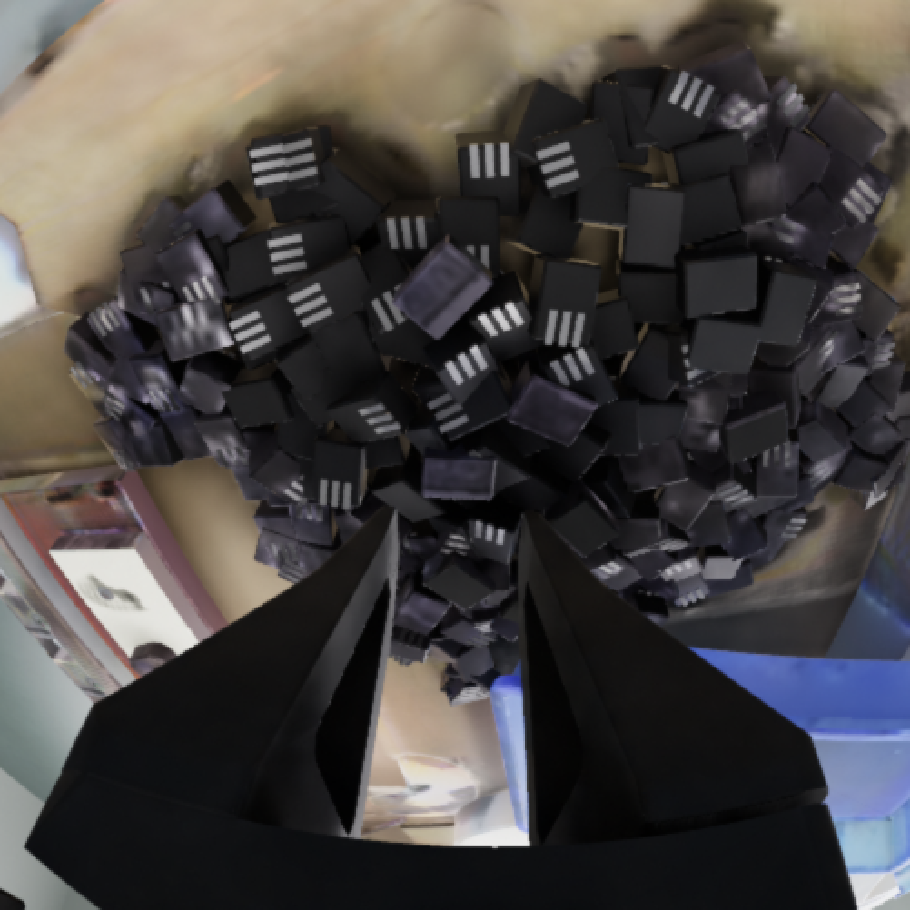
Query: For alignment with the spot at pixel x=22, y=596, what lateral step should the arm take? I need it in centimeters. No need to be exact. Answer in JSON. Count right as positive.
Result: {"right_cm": -17}
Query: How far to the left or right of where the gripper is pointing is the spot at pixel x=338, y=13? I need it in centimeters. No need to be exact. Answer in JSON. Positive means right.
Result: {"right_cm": -3}
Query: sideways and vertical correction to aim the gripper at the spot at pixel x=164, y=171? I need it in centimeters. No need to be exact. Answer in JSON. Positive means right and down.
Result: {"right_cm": -7, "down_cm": -7}
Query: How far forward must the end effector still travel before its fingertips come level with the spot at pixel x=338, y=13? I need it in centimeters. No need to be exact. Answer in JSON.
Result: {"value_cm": 3}
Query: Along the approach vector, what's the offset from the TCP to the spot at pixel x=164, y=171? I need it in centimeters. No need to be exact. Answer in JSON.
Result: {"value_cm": 4}
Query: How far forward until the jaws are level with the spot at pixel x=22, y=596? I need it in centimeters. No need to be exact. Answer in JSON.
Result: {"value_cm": 2}
